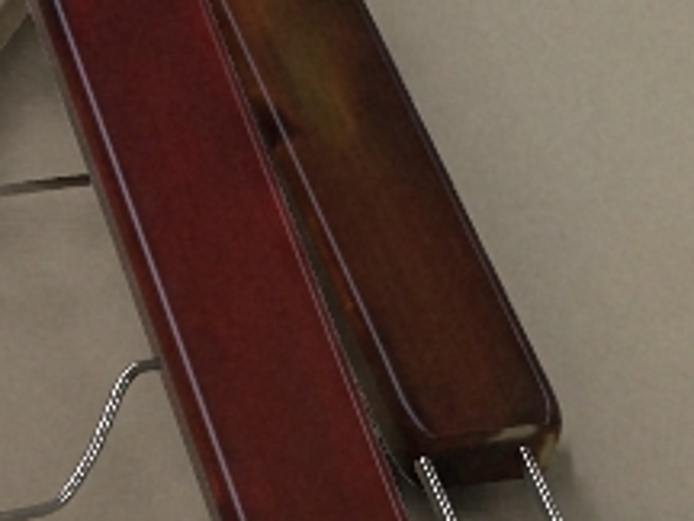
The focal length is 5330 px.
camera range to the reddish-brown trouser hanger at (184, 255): 860 mm
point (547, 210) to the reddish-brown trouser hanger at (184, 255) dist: 93 mm
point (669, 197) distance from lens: 933 mm
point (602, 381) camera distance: 896 mm
